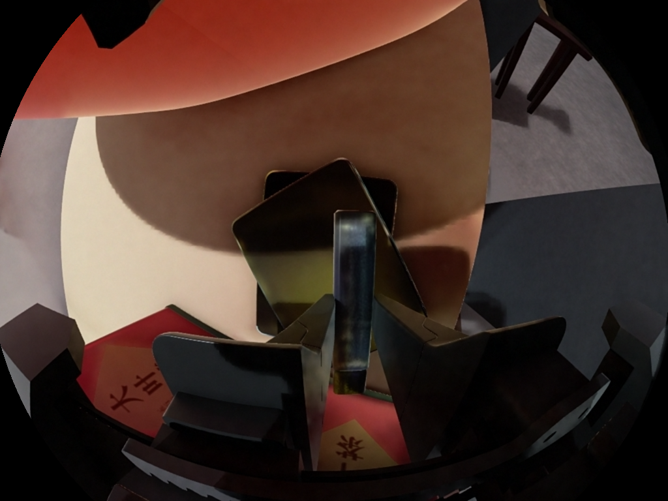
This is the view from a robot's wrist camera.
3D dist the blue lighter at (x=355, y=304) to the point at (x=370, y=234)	3 centimetres
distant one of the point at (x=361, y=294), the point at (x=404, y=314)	the point at (x=361, y=294)
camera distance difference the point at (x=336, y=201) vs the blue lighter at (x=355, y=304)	4 centimetres
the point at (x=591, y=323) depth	8 centimetres
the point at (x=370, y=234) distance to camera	10 centimetres
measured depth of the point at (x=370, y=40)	11 centimetres
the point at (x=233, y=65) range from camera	9 centimetres
